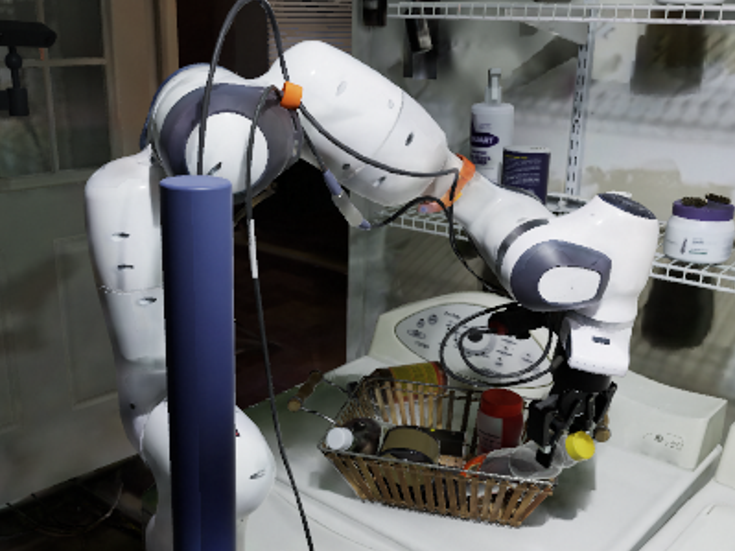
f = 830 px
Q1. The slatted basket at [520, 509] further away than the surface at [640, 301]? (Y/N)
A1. N

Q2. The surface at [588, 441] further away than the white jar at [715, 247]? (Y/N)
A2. N

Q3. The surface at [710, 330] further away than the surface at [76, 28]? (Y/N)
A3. N

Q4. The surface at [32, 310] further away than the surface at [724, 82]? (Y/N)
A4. Y

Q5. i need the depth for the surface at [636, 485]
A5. Looking through the camera, the surface at [636, 485] is about 1.27 meters away.

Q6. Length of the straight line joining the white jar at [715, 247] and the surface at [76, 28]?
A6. In the real scene, the white jar at [715, 247] and the surface at [76, 28] are separated by 1.78 meters, point to point.

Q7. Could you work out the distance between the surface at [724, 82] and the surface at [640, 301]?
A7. From the surface at [724, 82] to the surface at [640, 301] it is 0.45 meters.

